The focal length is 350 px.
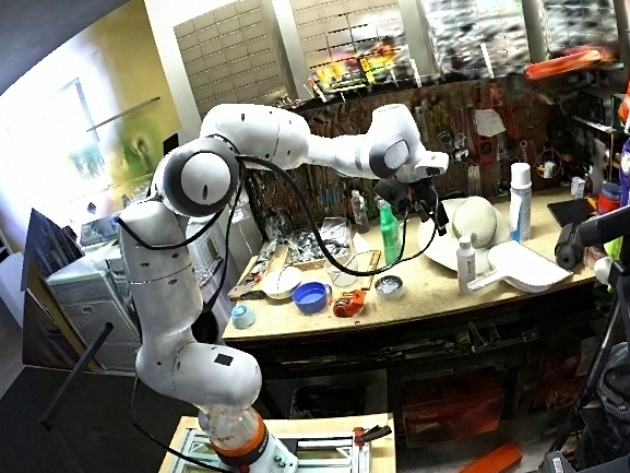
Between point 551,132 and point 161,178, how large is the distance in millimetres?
1434

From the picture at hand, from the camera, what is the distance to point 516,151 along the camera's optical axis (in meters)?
1.223

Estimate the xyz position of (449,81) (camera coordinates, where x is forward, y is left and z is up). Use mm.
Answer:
(948, -412, 478)

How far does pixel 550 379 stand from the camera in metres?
1.067

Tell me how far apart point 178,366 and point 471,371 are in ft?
3.602

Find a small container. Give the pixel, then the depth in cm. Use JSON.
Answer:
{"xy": [388, 286], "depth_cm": 102.4}

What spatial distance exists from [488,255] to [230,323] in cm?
83.7

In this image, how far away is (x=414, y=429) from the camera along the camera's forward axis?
1140mm

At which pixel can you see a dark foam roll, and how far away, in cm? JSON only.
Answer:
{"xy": [570, 255], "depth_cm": 80.5}

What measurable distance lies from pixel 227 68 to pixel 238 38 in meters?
0.104

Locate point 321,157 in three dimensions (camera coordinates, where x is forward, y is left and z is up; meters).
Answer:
(0.733, -0.014, 0.168)

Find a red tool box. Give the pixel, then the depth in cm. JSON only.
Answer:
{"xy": [446, 402], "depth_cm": 110.0}

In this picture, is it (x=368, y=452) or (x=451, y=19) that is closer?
(x=368, y=452)

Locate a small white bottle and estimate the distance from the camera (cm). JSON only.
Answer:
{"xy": [464, 259], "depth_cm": 85.6}

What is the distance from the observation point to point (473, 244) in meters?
1.003

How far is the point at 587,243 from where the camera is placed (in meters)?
0.306

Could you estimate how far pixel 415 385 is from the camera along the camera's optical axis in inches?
47.73

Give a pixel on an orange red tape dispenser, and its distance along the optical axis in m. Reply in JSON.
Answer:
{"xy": [347, 304], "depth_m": 0.974}

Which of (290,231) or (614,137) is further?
(290,231)

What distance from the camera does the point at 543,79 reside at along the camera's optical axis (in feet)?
3.508

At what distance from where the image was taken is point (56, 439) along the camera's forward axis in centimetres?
56.3
